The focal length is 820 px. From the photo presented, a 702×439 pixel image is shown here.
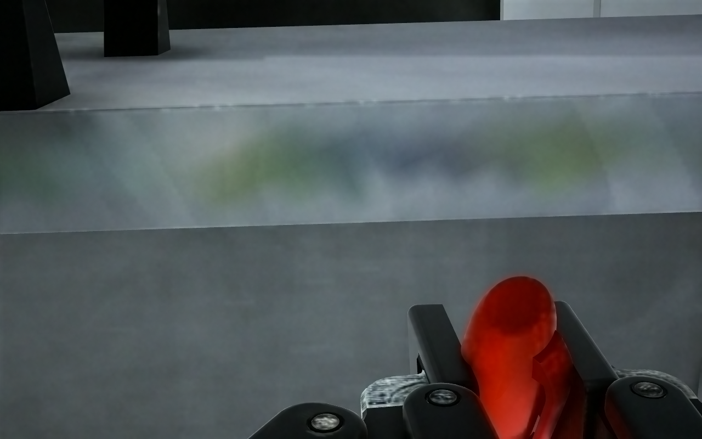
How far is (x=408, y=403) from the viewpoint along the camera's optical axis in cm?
12.3

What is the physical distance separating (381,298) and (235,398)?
0.202 ft

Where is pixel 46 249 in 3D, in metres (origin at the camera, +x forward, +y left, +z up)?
(0.262, 0.097, -0.010)

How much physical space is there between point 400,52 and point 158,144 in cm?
7.3

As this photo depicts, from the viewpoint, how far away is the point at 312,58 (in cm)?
15.7

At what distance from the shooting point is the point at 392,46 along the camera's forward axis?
0.584 feet

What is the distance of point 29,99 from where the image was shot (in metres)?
0.103

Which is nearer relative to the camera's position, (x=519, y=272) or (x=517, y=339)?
(x=517, y=339)

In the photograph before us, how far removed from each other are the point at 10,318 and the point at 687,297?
22.4cm

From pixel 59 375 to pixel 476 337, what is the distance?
18.7 cm

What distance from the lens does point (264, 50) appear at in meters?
0.176

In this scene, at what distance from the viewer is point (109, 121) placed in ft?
0.338

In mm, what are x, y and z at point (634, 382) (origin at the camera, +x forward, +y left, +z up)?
(127, -44, -25)

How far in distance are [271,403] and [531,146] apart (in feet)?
0.641

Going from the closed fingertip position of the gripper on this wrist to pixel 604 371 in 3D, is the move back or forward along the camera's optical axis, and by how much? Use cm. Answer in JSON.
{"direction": "back", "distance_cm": 3.4}

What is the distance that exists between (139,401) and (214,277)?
5.3 centimetres

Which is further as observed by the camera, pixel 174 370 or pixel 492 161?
pixel 174 370

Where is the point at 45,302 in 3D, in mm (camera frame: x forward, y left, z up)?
(267, 100, -27)

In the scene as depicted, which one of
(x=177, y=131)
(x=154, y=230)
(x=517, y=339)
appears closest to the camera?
(x=177, y=131)

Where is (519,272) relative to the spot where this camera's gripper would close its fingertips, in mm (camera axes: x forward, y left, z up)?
(97, -27, 9)

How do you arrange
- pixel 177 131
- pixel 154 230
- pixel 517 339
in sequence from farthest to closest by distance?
pixel 154 230, pixel 517 339, pixel 177 131

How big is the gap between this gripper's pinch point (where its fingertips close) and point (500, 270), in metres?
0.099

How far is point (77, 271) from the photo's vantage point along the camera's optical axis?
264 millimetres

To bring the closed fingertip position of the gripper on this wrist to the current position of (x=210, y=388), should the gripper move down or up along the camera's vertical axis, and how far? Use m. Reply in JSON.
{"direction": "down", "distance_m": 0.031}

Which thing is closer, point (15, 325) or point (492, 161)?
point (492, 161)

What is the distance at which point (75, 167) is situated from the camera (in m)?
0.105

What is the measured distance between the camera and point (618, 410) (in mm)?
121
